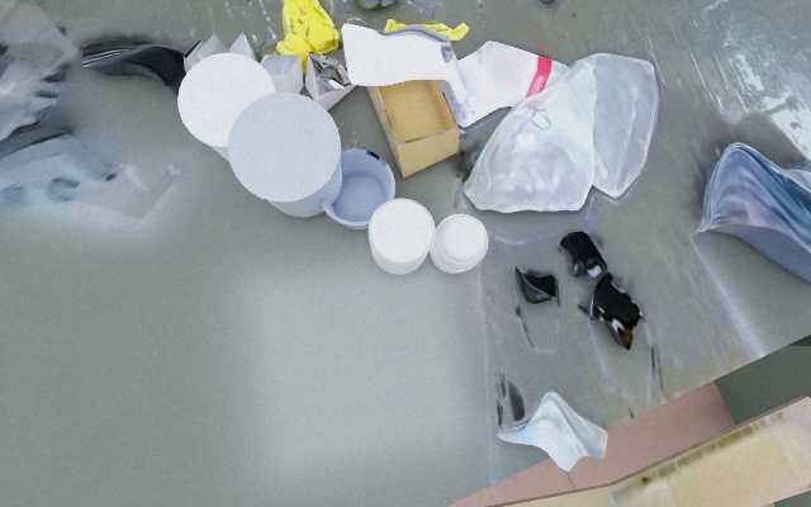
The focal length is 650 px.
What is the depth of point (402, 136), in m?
1.142
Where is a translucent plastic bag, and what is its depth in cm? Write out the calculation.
Pixel: (602, 99)
Edges: (491, 135), (652, 129)
Span in pixels = √((652 - 491)² + (135 - 129)²) = 161 px
True span ≈ 28.9 cm
Distance = focal length × true span / span in pixels = 650 × 28.9 / 161 = 116.7 cm
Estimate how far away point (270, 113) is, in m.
0.934
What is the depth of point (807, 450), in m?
1.135
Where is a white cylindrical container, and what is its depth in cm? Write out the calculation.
Pixel: (392, 236)
Edges: (370, 221), (429, 250)
Span in pixels = √((429 - 370)² + (250 - 221)²) = 66 px
True span ≈ 9.5 cm
Distance = focal length × true span / span in pixels = 650 × 9.5 / 66 = 93.6 cm
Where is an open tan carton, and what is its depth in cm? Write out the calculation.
Pixel: (435, 134)
Edges: (385, 132), (449, 106)
Span in pixels = √((449 - 385)² + (132 - 106)²) = 69 px
True span ≈ 11.9 cm
Distance = focal length × true span / span in pixels = 650 × 11.9 / 69 = 112.1 cm
